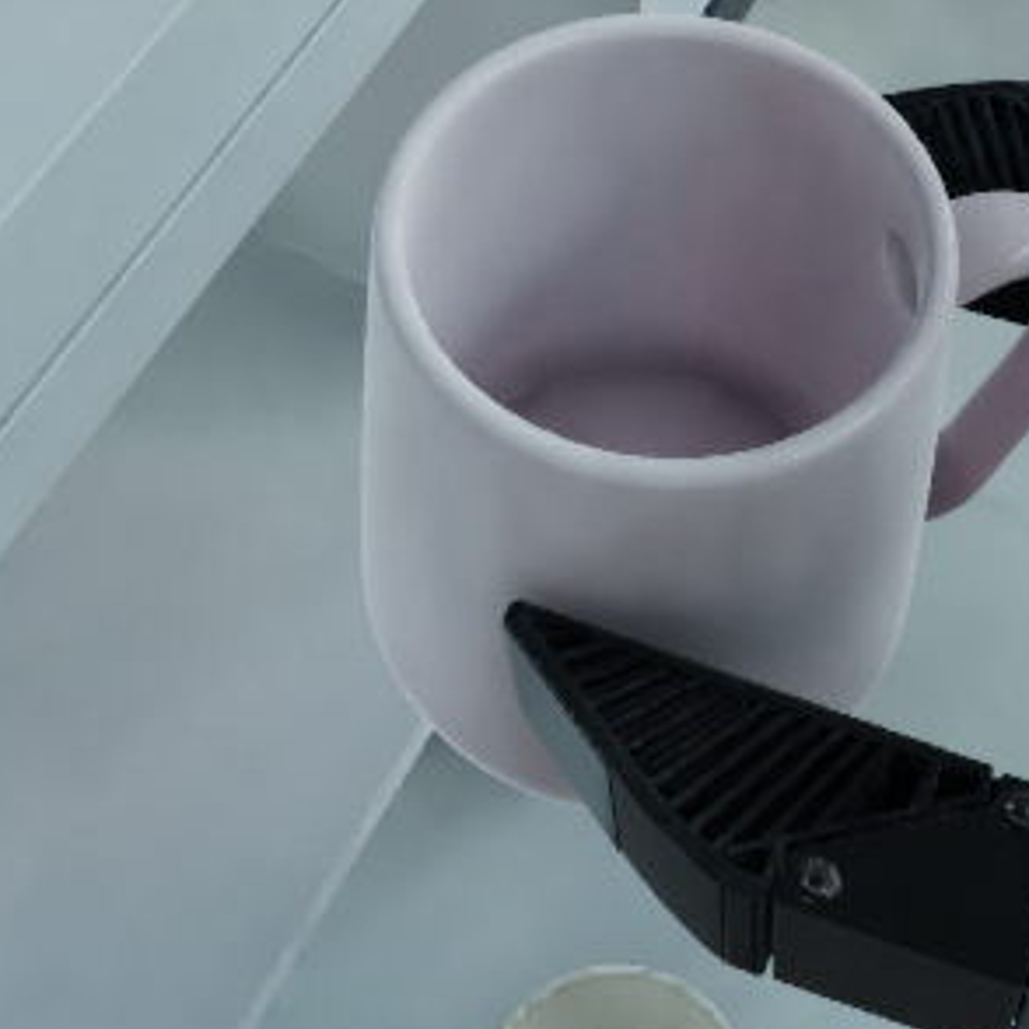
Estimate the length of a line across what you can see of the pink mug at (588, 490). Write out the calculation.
Real span ≈ 11.1 cm
Opposite edges: (434, 728), (856, 77)
Span in pixels = √((856 − 434)² + (728 − 77)²) = 776 px
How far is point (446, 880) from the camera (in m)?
0.706
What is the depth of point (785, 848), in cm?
22.9
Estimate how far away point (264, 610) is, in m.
0.482
